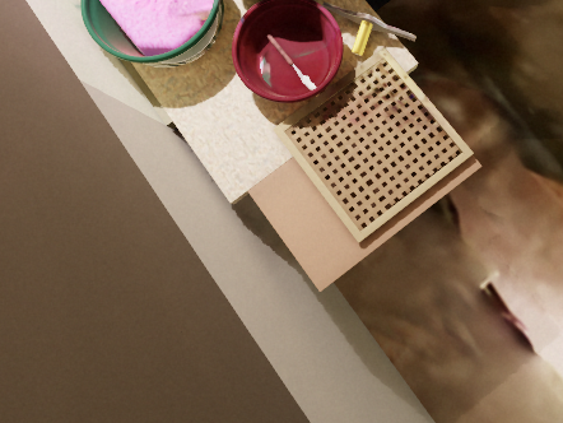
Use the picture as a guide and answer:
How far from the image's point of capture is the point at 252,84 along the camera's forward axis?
103.6cm

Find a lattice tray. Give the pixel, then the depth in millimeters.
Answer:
(371, 66), 1007 millimeters

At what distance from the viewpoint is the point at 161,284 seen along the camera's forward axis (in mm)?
594

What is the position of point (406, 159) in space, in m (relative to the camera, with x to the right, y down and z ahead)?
(0.352, -0.144, 0.973)

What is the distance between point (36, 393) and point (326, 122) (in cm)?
84.9

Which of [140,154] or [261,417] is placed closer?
[261,417]

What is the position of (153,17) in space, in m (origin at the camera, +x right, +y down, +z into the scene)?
(-0.338, -0.544, 1.084)

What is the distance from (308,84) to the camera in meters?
1.06

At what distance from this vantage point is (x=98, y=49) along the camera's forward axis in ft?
3.61

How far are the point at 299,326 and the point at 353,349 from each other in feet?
1.35

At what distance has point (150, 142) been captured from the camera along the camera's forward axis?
959 mm

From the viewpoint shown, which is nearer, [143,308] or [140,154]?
[143,308]

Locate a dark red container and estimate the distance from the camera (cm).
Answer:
(255, 57), 109.6 cm

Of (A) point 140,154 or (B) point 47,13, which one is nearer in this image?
(A) point 140,154

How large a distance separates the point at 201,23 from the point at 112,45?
24.7 cm

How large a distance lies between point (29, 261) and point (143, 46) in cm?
84.3

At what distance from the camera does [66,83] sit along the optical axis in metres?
0.78

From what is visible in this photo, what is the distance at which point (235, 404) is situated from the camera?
21.63 inches

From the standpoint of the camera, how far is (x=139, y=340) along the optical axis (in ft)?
1.58
